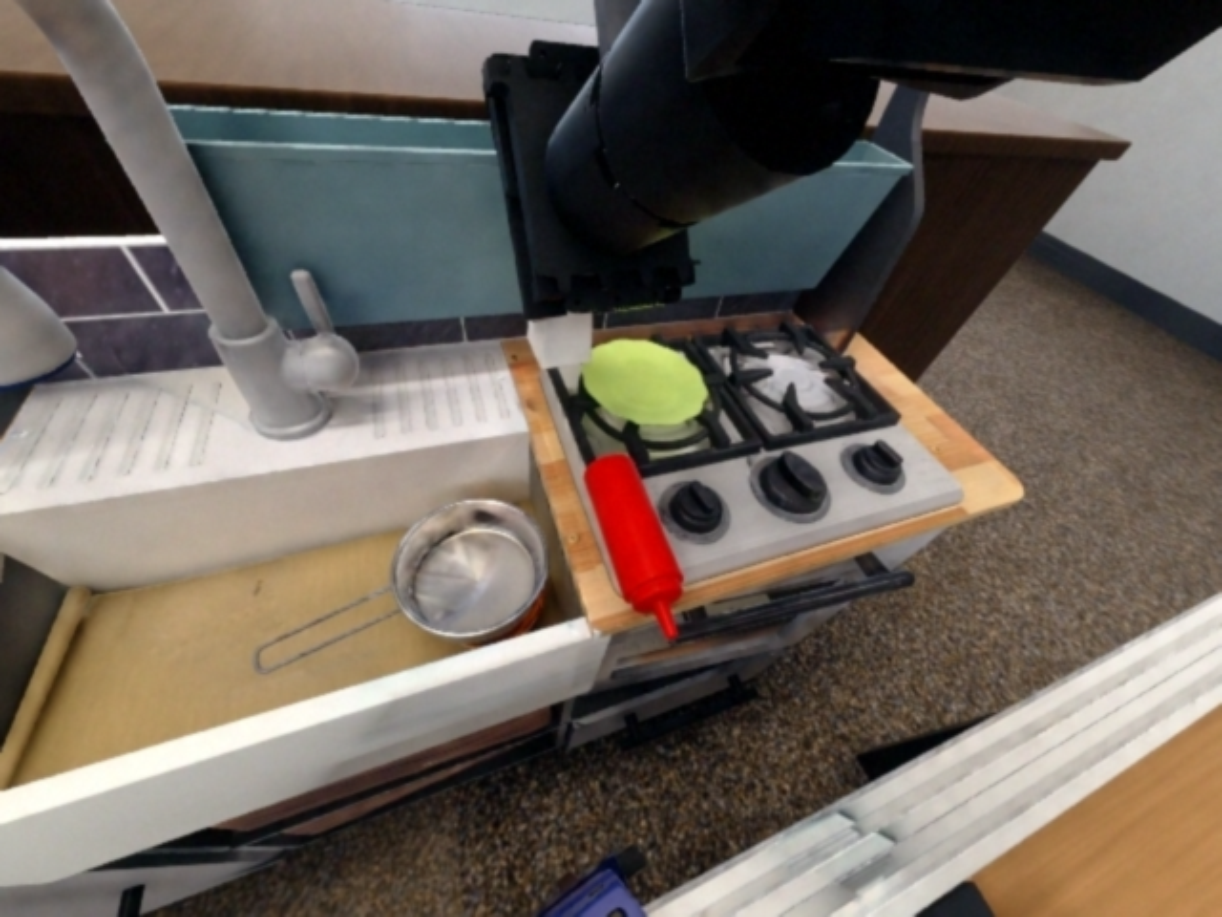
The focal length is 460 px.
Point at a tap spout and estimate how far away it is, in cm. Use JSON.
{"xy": [105, 71], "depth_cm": 17.7}
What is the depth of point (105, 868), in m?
0.31
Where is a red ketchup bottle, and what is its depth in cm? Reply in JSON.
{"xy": [642, 553], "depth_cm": 24.1}
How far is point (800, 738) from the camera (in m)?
0.72
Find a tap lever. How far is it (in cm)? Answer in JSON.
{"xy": [340, 360], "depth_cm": 29.8}
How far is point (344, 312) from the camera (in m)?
0.32
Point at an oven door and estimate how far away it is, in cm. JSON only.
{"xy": [728, 675], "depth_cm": 62.4}
